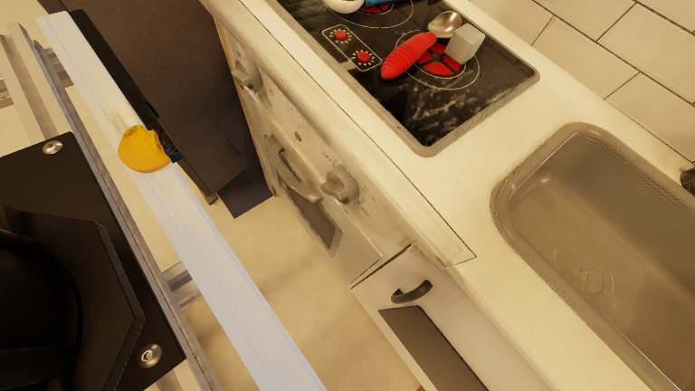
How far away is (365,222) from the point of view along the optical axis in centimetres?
28.8

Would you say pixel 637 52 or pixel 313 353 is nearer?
pixel 637 52

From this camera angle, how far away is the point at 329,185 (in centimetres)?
26.4

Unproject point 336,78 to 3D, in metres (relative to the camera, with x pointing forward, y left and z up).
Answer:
(0.243, 0.011, 0.111)

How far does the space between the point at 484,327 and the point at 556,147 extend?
172 mm

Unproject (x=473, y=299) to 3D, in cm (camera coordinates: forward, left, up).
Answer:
(17.8, -8.7, -7.2)

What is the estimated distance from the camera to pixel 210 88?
0.500 metres

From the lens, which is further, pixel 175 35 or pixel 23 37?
pixel 175 35

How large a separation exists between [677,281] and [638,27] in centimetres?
25.2

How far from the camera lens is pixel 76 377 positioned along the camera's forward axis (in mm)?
80

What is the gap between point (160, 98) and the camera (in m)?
0.436

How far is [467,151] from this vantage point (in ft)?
0.741

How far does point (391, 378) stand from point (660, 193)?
1.928ft

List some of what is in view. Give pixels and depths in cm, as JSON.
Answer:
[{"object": "oven door", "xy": [303, 191], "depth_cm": 35.2}, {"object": "oven knob", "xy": [345, 184], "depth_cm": 24.4}, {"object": "spoon", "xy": [390, 71], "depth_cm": 23.7}, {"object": "cube", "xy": [461, 45], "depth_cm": 25.5}]

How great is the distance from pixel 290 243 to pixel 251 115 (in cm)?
37.8

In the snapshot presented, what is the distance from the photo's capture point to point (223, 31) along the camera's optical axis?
324 mm

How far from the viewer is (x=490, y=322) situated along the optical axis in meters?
0.194

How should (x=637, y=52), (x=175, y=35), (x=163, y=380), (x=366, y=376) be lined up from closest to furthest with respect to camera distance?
(x=163, y=380), (x=637, y=52), (x=175, y=35), (x=366, y=376)
